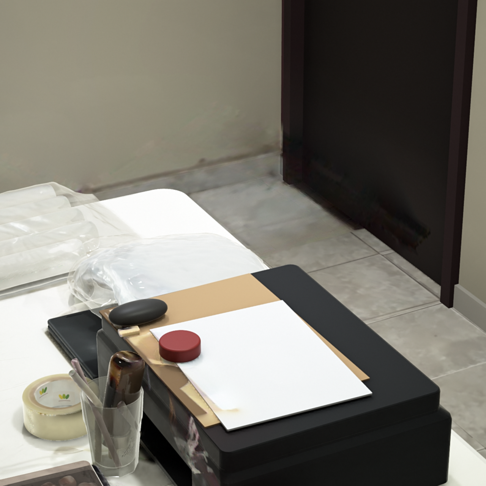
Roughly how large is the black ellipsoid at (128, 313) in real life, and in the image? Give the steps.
Real size: about 8.9 cm
Endpoints: (108, 319), (167, 304)
Size in pixels = sqrt((167 - 108)^2 + (319 - 304)^2) = 61 px
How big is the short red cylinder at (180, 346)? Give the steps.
Real size: about 5.8 cm
Endpoints: (158, 346), (200, 346)
Size in pixels = 200 - 158 = 42 px
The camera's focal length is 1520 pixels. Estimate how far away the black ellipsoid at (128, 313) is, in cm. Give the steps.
Depth = focal length * real size / size in pixels = 1520 * 8.9 / 61 = 221.8 cm
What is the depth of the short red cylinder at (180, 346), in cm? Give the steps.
Depth = focal length * real size / size in pixels = 1520 * 5.8 / 42 = 209.9 cm
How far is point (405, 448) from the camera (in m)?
2.04
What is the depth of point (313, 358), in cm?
210.2
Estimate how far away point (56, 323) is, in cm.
247.0
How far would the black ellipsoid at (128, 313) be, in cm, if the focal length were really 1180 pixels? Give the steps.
Depth = focal length * real size / size in pixels = 1180 * 8.9 / 61 = 172.2 cm
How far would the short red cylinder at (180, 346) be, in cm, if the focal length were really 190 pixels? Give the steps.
Depth = focal length * real size / size in pixels = 190 * 5.8 / 42 = 26.2 cm
